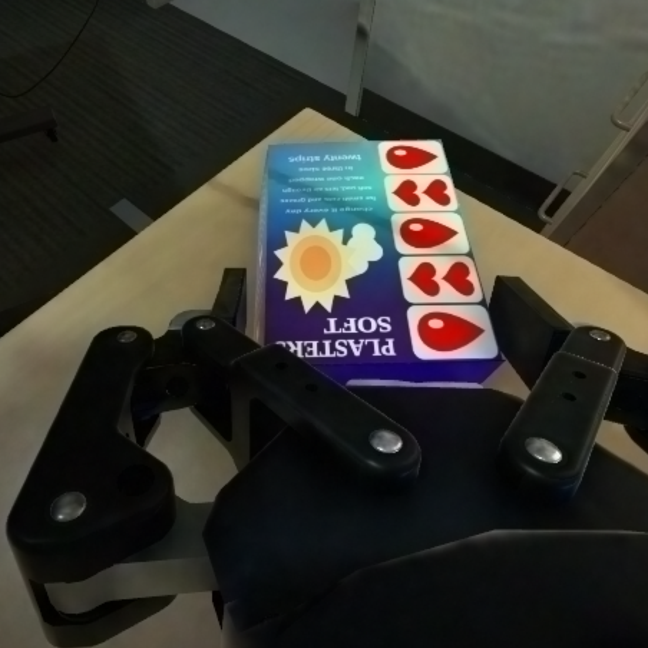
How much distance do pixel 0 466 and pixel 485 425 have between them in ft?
0.52

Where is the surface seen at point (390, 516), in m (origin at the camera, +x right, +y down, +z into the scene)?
(0.010, 0.029, 0.073)

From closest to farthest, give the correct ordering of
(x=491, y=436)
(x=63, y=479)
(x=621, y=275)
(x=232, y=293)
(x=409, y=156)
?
(x=63, y=479), (x=491, y=436), (x=232, y=293), (x=409, y=156), (x=621, y=275)

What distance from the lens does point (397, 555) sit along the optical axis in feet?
0.22

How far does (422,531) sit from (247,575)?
0.087ft

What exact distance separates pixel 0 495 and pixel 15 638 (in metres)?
0.04

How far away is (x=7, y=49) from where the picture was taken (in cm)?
141.2

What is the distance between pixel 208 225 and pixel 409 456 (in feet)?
0.53

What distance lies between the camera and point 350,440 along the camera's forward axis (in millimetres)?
77

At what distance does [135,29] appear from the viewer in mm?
1512

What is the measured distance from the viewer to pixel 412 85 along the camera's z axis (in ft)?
3.88

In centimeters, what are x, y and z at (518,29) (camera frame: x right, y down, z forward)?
(39.9, -61.7, 94.8)

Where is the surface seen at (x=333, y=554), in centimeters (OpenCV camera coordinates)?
(0.1, 3.2, 6.7)

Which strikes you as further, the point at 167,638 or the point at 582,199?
the point at 582,199

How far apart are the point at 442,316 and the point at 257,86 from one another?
1492mm

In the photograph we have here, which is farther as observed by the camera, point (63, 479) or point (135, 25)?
point (135, 25)

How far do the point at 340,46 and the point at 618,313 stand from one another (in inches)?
65.00

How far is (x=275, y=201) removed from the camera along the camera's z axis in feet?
0.56

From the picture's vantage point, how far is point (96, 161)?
120.3 centimetres

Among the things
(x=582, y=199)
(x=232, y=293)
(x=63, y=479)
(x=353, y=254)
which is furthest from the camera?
(x=582, y=199)

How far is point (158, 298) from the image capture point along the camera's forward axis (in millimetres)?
186

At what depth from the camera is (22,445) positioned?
154mm

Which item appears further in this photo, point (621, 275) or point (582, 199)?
point (621, 275)
